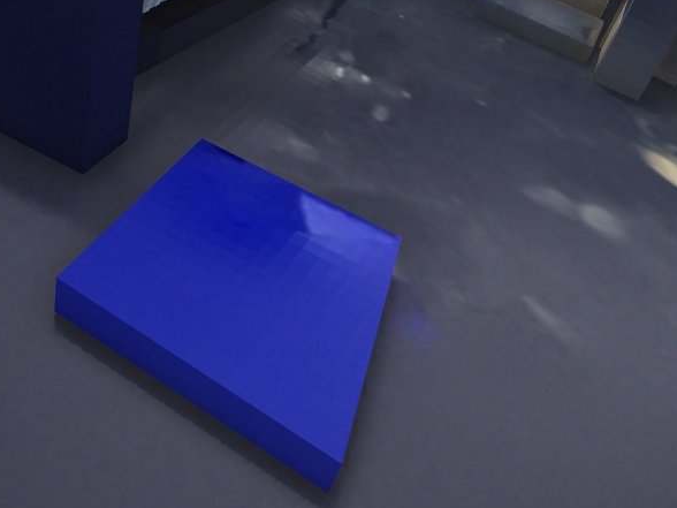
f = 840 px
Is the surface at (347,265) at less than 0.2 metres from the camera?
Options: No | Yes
Yes
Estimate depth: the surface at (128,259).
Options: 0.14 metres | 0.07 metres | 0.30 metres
0.14 metres
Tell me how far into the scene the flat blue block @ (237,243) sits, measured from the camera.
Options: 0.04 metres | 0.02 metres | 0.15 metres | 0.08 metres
0.15 metres
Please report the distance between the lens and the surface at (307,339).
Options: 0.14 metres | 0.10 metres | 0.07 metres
0.14 metres
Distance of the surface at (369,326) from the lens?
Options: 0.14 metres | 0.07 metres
0.14 metres
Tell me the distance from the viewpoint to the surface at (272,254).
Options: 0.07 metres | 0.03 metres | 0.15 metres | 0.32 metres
0.15 metres
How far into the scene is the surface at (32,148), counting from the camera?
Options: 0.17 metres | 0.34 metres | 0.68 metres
0.17 metres
